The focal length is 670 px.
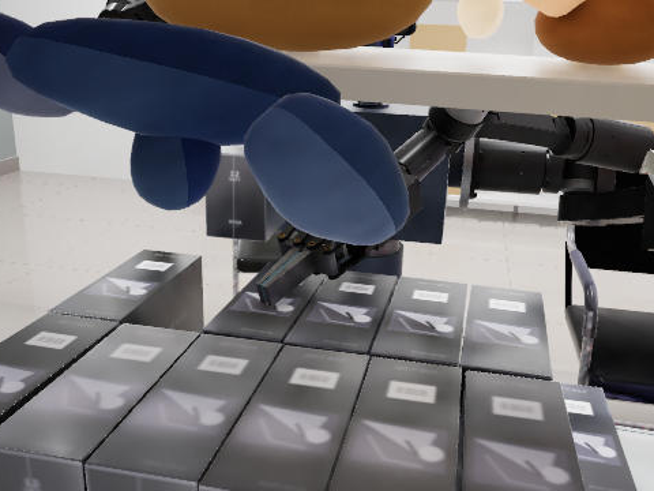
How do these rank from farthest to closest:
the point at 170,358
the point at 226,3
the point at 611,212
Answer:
the point at 611,212 > the point at 170,358 > the point at 226,3

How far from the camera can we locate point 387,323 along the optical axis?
0.612 metres

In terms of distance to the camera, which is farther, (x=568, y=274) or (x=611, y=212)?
(x=568, y=274)

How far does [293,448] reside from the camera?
0.429m

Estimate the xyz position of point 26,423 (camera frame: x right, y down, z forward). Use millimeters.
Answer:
(-200, 118, 448)

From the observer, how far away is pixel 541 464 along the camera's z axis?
419mm

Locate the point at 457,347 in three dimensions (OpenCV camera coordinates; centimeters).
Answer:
(11.2, 8.7, 57.1)

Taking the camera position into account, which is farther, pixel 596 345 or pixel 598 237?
pixel 598 237

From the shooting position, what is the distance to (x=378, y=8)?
468mm

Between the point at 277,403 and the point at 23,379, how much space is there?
192 mm

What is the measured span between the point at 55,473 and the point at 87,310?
0.225 m

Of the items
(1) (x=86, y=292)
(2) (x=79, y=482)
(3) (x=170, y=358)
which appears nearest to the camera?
(2) (x=79, y=482)

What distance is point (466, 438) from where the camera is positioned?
444 mm

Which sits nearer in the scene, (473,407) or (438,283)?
(473,407)

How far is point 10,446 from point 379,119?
0.850 meters

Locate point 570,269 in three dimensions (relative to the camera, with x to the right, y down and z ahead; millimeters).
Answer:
(742, 73, 2020)

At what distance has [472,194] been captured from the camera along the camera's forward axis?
119.4 centimetres

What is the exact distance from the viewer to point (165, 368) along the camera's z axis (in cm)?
52.2

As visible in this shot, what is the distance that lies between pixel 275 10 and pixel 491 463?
1.091 feet

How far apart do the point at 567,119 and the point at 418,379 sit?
508 millimetres

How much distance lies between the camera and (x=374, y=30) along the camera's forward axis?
48.8 centimetres

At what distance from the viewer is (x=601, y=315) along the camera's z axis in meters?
1.921

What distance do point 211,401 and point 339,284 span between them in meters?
0.252
